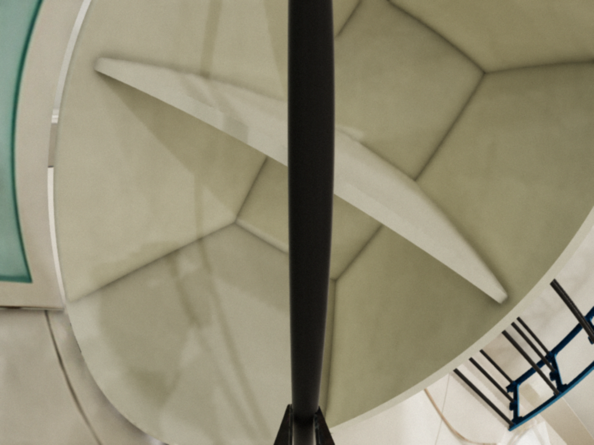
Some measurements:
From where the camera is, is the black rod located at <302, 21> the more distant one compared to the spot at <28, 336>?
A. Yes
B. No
B. No

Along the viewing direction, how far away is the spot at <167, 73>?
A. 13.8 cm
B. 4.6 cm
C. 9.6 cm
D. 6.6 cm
A. 13.8 cm

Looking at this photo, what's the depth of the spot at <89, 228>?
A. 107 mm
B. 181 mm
B. 181 mm

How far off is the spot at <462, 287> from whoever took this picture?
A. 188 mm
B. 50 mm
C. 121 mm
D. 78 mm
A. 188 mm

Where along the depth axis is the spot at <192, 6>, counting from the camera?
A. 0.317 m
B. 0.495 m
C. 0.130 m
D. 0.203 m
C. 0.130 m

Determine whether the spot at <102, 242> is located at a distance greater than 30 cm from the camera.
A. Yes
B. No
B. No

